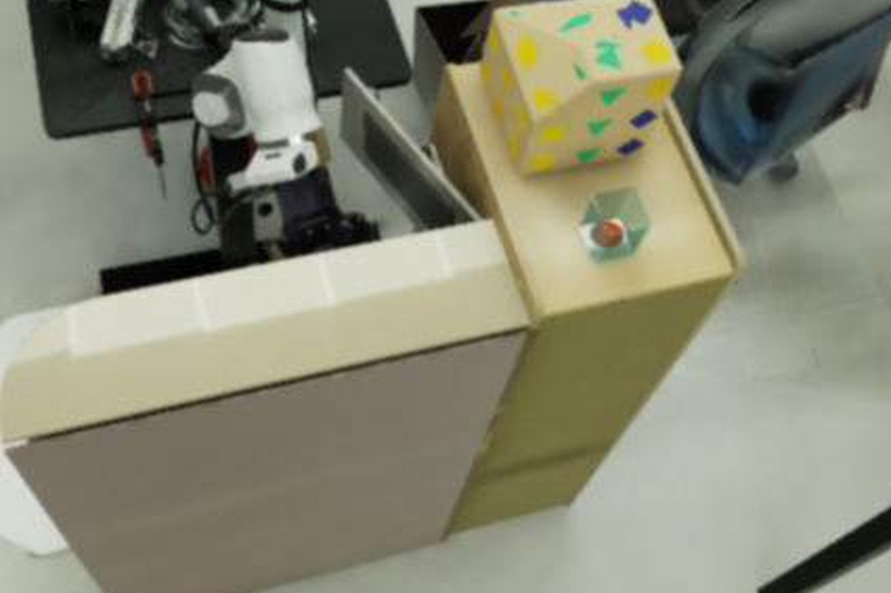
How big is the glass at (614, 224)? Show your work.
True size ≈ 9.2 cm
Opposite edges: (606, 190), (623, 259)
Size in pixels = sqrt((623 - 606)^2 + (259 - 190)^2) = 71 px
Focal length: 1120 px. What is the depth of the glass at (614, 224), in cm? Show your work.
Depth = focal length * true size / size in pixels = 1120 * 9.2 / 71 = 145.1 cm
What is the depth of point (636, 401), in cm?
176.9
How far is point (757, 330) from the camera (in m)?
2.529
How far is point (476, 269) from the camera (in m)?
1.384
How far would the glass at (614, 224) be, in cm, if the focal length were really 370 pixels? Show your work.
Depth = focal length * true size / size in pixels = 370 * 9.2 / 71 = 47.9 cm
